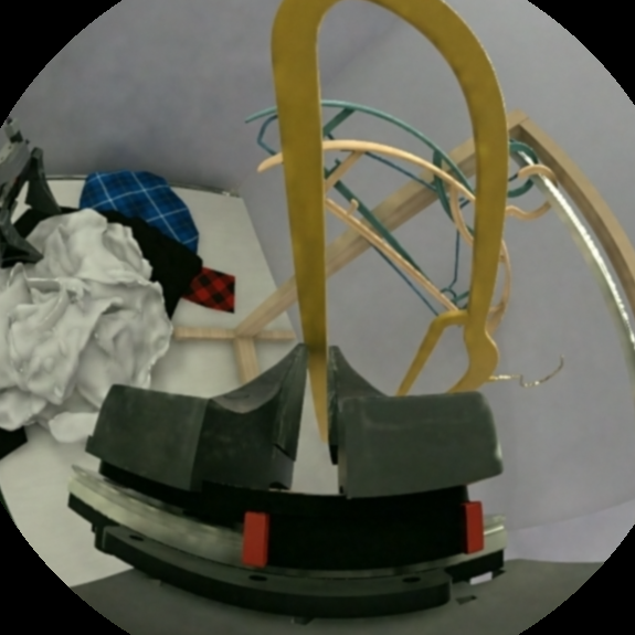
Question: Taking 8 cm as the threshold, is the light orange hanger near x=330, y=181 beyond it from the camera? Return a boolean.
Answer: true

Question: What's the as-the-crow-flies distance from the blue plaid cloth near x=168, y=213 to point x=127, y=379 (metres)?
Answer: 0.358 m

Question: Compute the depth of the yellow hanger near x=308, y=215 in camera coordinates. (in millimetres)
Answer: 81 mm

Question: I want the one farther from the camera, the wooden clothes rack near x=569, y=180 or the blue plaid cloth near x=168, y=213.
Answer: the blue plaid cloth

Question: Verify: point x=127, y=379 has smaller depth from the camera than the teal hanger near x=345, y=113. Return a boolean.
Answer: false

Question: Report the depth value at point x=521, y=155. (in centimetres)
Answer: 16.3 cm

